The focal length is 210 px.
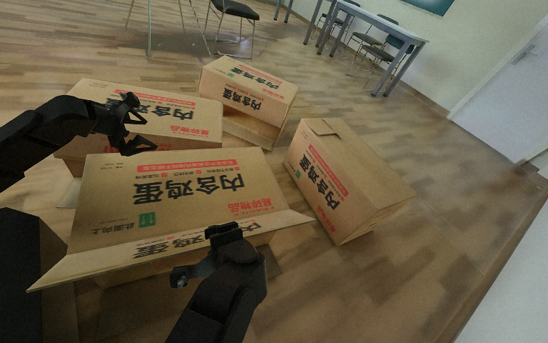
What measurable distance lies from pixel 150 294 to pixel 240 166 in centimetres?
53.5

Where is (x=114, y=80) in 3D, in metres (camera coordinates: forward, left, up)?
(1.466, 1.133, 0.646)

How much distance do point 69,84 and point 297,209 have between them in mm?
1624

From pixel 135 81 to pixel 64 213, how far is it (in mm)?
1118

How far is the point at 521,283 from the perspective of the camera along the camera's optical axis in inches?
36.17

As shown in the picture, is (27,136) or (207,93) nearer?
(27,136)

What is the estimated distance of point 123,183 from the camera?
63.3cm

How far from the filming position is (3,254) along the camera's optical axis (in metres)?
0.498

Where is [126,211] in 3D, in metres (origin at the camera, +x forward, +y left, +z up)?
(0.582, 0.416, -0.112)

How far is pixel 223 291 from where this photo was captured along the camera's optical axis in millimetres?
269

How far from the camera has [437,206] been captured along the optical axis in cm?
154.0

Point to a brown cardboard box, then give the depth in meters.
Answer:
(250, 92), 1.306 meters

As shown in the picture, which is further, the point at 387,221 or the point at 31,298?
the point at 387,221

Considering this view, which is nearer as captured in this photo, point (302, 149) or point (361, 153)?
point (361, 153)

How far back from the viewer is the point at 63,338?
0.504m

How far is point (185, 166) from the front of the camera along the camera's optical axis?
2.431 feet

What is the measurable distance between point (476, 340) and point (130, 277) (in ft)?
4.085

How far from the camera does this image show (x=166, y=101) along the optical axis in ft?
3.184
